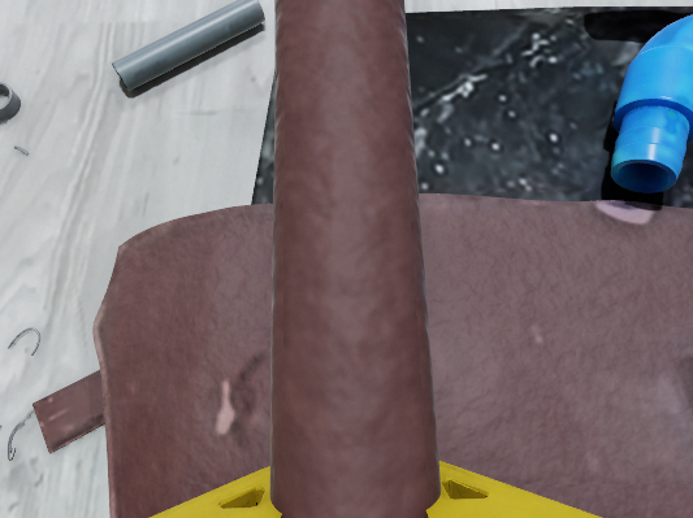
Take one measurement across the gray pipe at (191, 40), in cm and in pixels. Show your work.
Real size ≈ 14.2 cm
Opposite edges: (119, 77), (261, 6)
Apparent size = sqrt((261 - 119)^2 + (77 - 6)^2) = 159 px
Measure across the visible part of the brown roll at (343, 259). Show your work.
Real size ≈ 2.2 cm
Opposite edges: (271, 259), (423, 259)
Apparent size = 423 - 271 = 152 px
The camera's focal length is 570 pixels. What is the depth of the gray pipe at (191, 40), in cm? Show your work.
Distance = focal length * real size / apparent size = 570 * 14.2 / 159 = 50.9 cm
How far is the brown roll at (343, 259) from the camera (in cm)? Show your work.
Distance = focal length * real size / apparent size = 570 * 2.2 / 152 = 8.2 cm
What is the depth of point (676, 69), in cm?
14.0
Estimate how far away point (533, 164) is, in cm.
15.5
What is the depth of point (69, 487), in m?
0.386
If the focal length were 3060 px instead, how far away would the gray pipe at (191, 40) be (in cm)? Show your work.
Distance = focal length * real size / apparent size = 3060 * 14.2 / 159 = 273.3 cm
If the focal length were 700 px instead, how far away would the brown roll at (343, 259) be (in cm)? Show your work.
Distance = focal length * real size / apparent size = 700 * 2.2 / 152 = 10.1 cm
